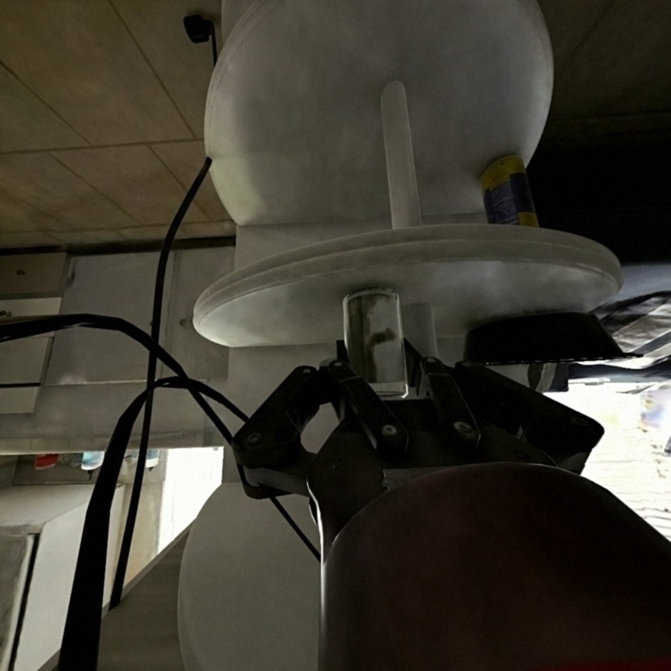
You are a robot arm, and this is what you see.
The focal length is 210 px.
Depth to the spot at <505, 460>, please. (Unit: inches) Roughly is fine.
Close to 3 inches.
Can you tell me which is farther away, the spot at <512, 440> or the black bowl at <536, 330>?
The black bowl at <536, 330> is more distant.
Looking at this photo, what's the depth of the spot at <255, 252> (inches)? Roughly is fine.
18 inches, roughly.
